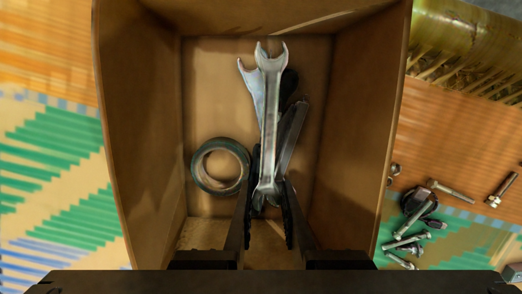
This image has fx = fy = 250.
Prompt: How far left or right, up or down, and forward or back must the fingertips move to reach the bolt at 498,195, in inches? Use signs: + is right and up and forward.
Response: 9.4, -1.2, 2.2

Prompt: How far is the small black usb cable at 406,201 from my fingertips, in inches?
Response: 6.3

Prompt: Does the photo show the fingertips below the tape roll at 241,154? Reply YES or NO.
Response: YES

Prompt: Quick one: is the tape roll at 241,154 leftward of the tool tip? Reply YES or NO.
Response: YES

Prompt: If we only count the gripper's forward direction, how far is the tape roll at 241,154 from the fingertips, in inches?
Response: 1.0

